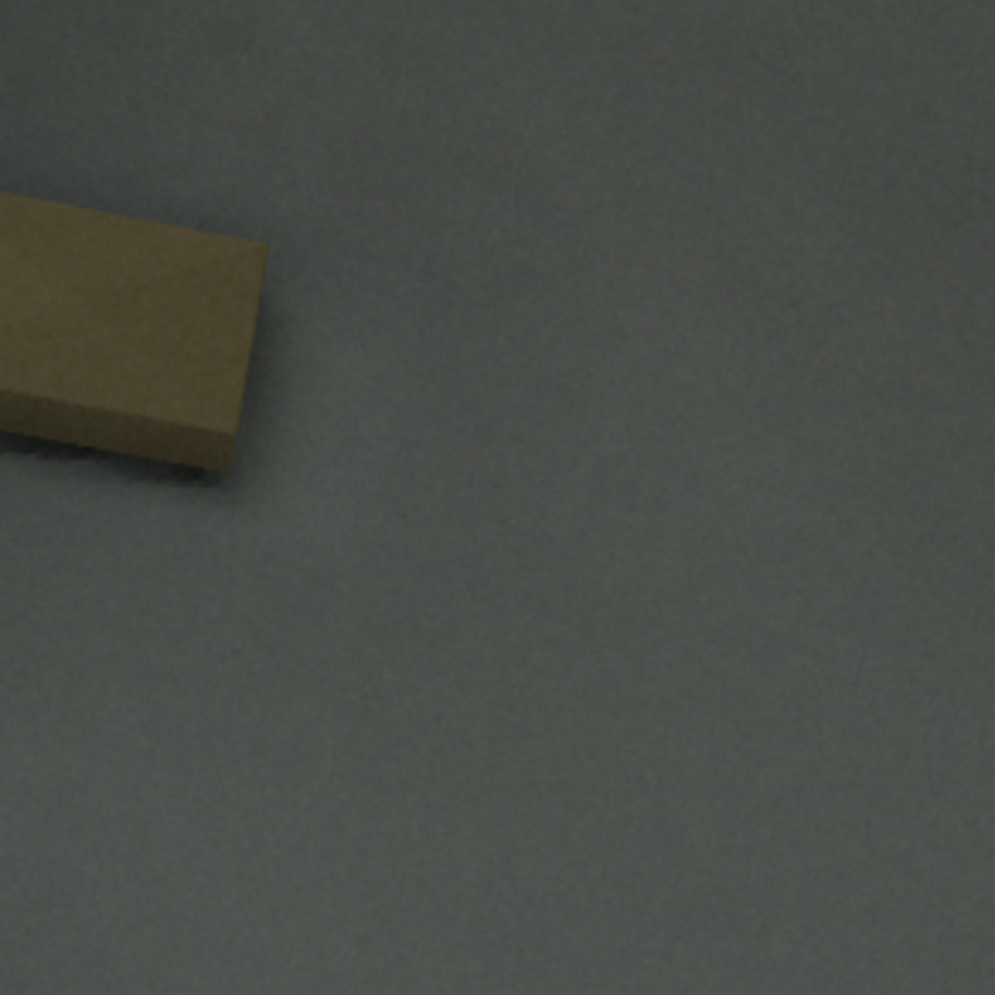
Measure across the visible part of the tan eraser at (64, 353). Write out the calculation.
Physical size ≈ 5.2 cm
Opposite edges: (49, 439), (91, 210)
Apparent size = √((91 - 49)² + (439 - 210)²) = 233 px
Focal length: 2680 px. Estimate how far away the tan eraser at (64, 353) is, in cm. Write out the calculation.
Distance = focal length × physical size / apparent size = 2680 × 5.2 / 233 = 59.8 cm
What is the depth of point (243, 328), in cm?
57.4
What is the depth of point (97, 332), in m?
0.566
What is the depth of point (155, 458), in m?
0.569
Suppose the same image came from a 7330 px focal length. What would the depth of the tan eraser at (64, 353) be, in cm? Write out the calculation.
Distance = focal length × physical size / apparent size = 7330 × 5.2 / 233 = 163.6 cm
